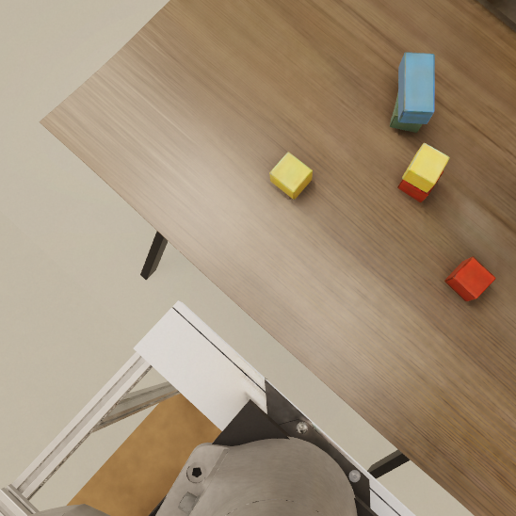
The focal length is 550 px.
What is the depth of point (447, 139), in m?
0.573
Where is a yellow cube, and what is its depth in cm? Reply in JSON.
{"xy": [417, 176], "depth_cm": 50.5}
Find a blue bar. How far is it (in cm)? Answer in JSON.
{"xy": [422, 68], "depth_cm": 52.2}
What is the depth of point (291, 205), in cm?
54.7
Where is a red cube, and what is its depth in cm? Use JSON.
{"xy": [479, 277], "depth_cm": 51.6}
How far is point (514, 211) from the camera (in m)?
0.563
